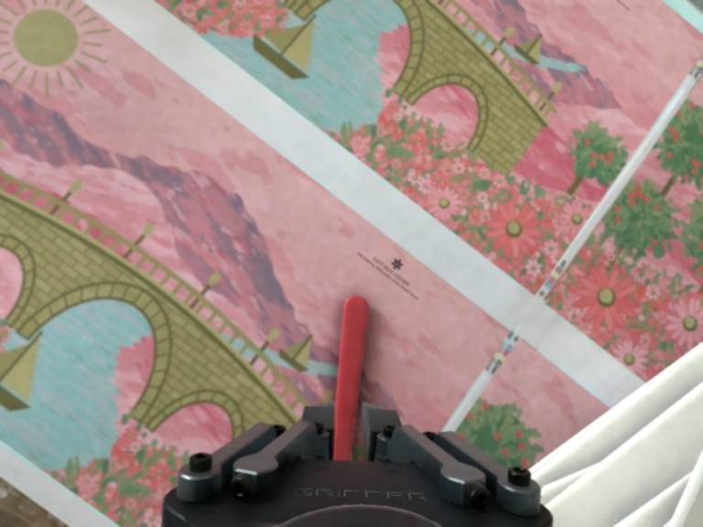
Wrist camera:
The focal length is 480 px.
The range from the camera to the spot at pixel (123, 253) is 26 cm.
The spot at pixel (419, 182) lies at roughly 28 cm from the camera.
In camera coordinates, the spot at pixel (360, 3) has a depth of 29 cm.
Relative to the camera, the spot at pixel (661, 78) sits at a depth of 31 cm.
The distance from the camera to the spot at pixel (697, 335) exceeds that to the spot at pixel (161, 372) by 4 cm.
